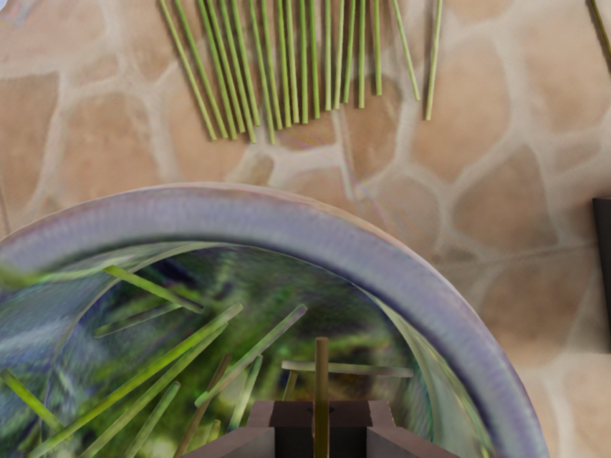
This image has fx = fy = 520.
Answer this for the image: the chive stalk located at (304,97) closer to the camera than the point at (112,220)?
No

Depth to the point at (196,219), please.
17.2 cm

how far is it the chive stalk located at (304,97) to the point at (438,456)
37.0 cm

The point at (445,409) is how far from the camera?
23.8 cm

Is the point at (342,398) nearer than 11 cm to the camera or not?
No

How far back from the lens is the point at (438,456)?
9.5 cm

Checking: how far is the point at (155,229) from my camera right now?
17.3 cm

